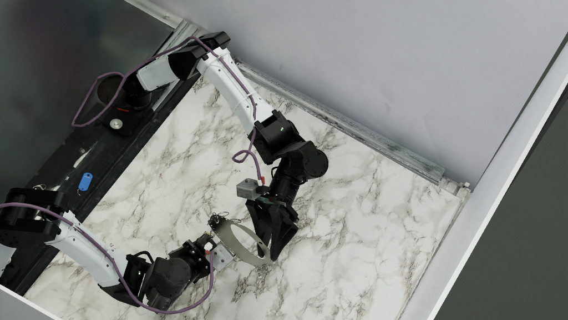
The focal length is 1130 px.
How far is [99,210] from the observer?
251.9cm

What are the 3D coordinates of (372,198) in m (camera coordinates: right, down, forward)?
(0.209, 0.090, 2.663)

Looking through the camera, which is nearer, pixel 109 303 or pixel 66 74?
pixel 109 303

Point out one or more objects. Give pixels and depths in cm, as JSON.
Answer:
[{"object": "flat ring shaped plate", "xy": [237, 249], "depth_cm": 231.0}]

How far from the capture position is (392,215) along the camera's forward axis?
104.18 inches

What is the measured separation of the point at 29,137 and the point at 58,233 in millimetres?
638

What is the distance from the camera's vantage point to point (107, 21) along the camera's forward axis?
2.810 meters

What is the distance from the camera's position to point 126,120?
2644 mm

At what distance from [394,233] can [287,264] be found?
27.5 centimetres

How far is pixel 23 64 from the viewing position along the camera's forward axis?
8.849 feet

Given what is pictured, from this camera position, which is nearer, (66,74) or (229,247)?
(229,247)

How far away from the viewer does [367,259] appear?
101.22 inches

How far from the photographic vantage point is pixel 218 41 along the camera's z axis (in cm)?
228.3

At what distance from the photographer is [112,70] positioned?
2.732 m

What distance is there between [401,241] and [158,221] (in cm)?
56.1

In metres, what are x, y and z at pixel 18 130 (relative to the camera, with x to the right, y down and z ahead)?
(-0.612, -0.068, 2.595)

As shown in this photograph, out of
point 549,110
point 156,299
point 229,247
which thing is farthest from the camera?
point 229,247

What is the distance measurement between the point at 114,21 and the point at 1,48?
0.286 m
